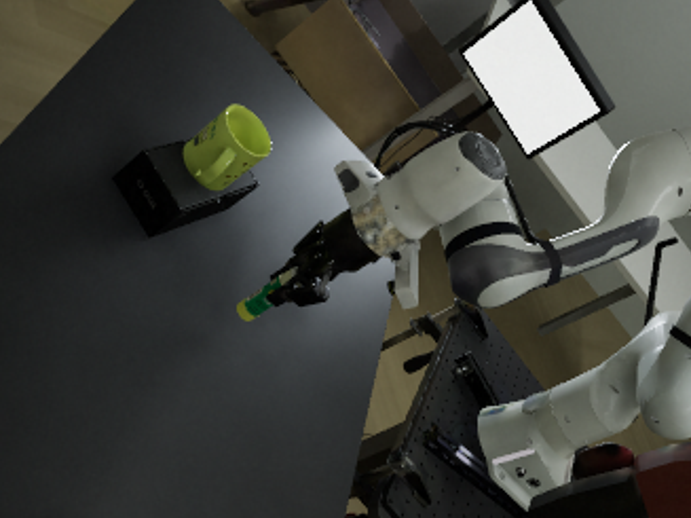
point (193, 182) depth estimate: 123 centimetres
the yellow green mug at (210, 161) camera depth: 121 centimetres
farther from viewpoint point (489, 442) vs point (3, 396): point (489, 442)
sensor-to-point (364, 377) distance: 145 centimetres
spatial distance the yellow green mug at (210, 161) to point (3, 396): 44 centimetres
